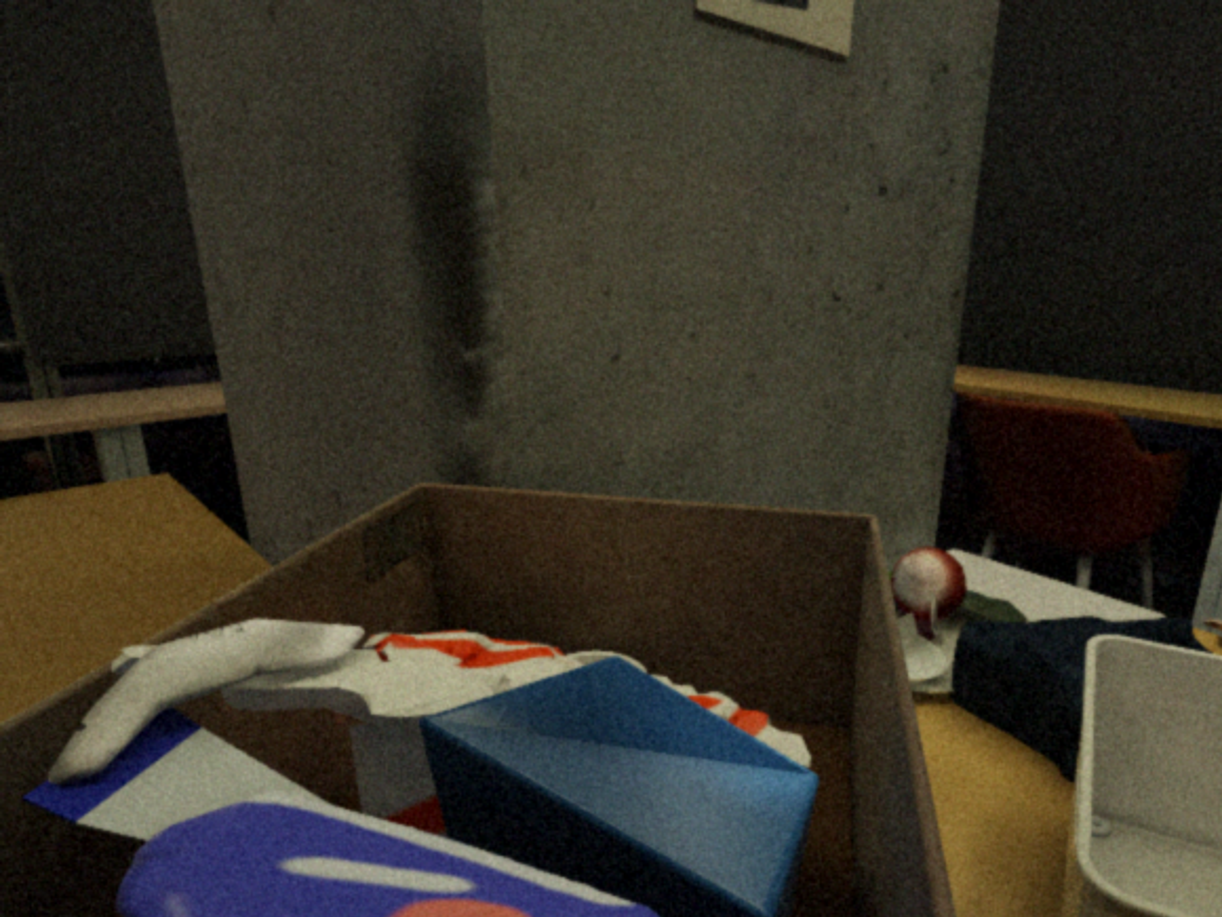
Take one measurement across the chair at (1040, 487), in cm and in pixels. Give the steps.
Actual size ≈ 66.1 cm
Edges: (963, 467), (1171, 521)
Apparent size = √((1171 − 963)² + (521 − 467)²) = 215 px
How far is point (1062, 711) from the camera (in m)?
0.687
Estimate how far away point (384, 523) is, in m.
0.569
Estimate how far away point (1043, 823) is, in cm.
63.7
